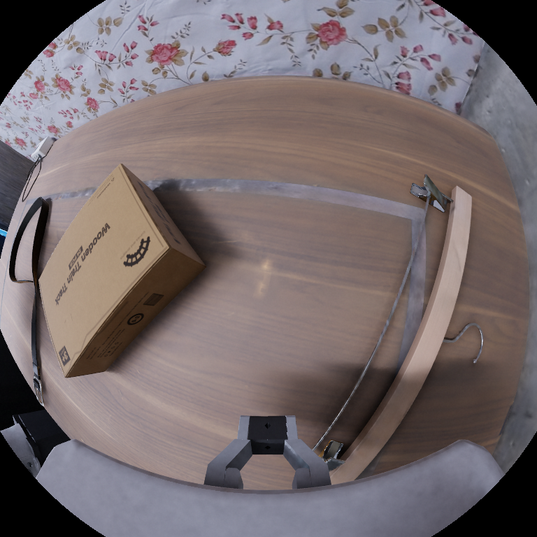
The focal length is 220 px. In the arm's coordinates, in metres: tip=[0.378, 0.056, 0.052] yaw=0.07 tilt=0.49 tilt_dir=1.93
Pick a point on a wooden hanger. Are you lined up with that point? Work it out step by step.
Wooden hanger: at (429, 341)
Going straight down, the gripper lands at: (281, 380)
Error right in the image ~ 0.137 m
Error up in the image ~ 0.029 m
Image right, in the arm's axes = (cos(yaw), sin(yaw)) = (cos(0.07), sin(0.07)) = (0.998, 0.070)
Image up, in the arm's axes = (-sin(yaw), cos(yaw)) = (-0.070, 0.998)
Move = error right * image right + error up * image up = 0.137 * (0.998, 0.070) + 0.029 * (-0.070, 0.998) = (0.135, 0.039) m
Target = tip + move = (0.378, 0.056) + (0.135, 0.039) = (0.513, 0.095) m
Distance to move = sqrt(0.135**2 + 0.039**2) = 0.141 m
Lined up (within 0.02 m)? 0.141 >= 0.02, so no
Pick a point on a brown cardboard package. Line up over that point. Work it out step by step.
Brown cardboard package: at (110, 256)
Going straight down, the gripper lands at: (281, 380)
Error right in the image ~ -0.142 m
Error up in the image ~ 0.103 m
Image right, in the arm's axes = (cos(yaw), sin(yaw)) = (cos(0.07), sin(0.07)) = (0.998, 0.070)
Image up, in the arm's axes = (-sin(yaw), cos(yaw)) = (-0.070, 0.998)
Move = error right * image right + error up * image up = -0.142 * (0.998, 0.070) + 0.103 * (-0.070, 0.998) = (-0.149, 0.093) m
Target = tip + move = (0.378, 0.056) + (-0.149, 0.093) = (0.229, 0.149) m
Distance to move = sqrt((-0.149)**2 + 0.093**2) = 0.176 m
Already lined up (within 0.02 m)? 0.176 >= 0.02, so no
